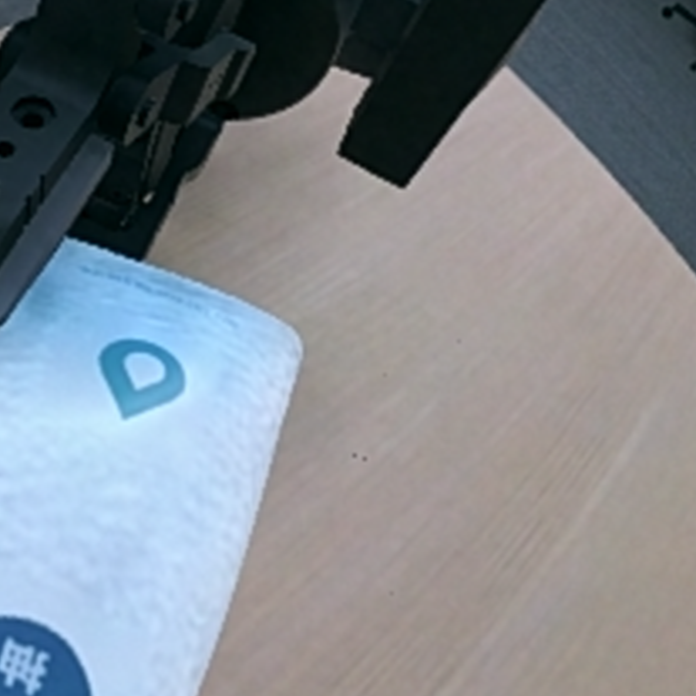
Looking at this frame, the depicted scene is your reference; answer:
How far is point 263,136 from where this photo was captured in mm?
437

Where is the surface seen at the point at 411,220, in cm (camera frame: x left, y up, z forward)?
(-3.9, 7.6, 46.0)

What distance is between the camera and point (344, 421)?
37.2 centimetres

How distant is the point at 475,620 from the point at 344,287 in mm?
184

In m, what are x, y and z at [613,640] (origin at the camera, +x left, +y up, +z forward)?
(-0.152, -0.158, 0.391)

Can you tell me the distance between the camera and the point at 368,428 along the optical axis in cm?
37.7

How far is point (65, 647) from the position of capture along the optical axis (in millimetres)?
81

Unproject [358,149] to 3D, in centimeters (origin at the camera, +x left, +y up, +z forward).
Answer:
(-0.4, 6.3, 23.9)

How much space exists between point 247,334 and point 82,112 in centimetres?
4.0

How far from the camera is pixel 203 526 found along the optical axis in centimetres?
9.4

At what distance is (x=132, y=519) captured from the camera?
0.293 feet

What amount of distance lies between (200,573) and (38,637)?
22mm

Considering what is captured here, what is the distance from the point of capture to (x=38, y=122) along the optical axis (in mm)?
102

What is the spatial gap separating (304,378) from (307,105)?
192mm

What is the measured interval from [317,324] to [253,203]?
77 millimetres

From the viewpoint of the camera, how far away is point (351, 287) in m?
0.413

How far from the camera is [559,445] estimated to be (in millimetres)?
434
